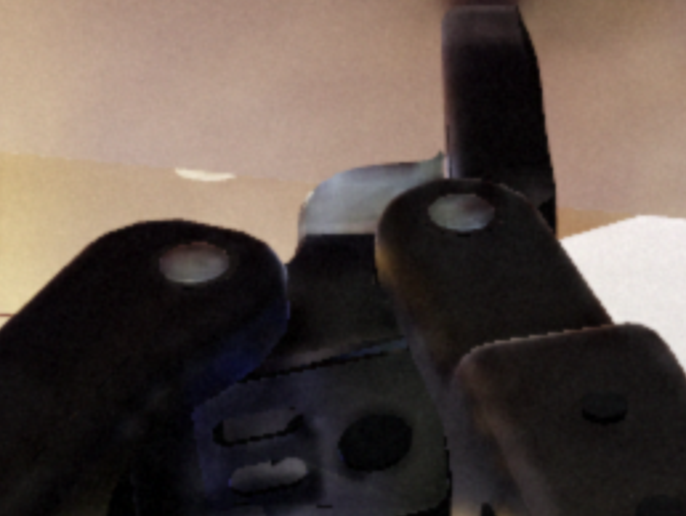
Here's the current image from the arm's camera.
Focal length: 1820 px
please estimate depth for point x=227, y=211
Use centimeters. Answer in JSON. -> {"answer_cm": 55.3}
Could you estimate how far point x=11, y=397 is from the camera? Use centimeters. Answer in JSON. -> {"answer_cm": 10.7}
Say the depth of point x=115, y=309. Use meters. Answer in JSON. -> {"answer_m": 0.115}
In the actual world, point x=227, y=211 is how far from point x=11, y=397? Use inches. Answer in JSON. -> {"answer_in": 17.6}
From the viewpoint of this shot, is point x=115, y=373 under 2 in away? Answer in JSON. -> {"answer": false}
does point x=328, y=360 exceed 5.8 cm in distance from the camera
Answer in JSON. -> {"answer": true}
